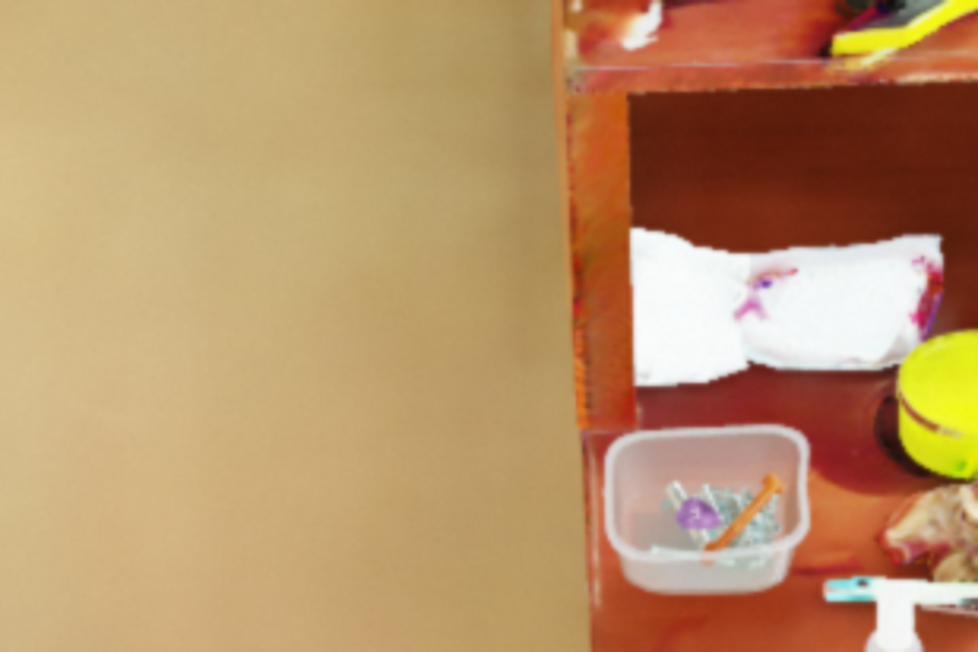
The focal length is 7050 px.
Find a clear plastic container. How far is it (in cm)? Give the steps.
Position in the image: (634, 476)
Edge pixels: (605, 509), (809, 509)
Span in pixels = 809 - 605 = 204 px
Real span ≈ 11.6 cm
Distance from the camera = focal length · real span / span in pixels = 7050 · 11.6 / 204 = 400.9 cm
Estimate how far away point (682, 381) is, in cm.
416.9
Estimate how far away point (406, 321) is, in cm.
458.7
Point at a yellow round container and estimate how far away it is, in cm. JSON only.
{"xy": [932, 447], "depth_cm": 408.4}
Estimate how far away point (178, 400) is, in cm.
463.7
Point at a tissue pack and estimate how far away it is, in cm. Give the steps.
Position in the image: (875, 302)
Edge pixels: (731, 303), (936, 303)
Span in pixels = 936 - 731 = 205 px
Real span ≈ 12.0 cm
Distance from the camera = focal length · real span / span in pixels = 7050 · 12.0 / 205 = 412.7 cm
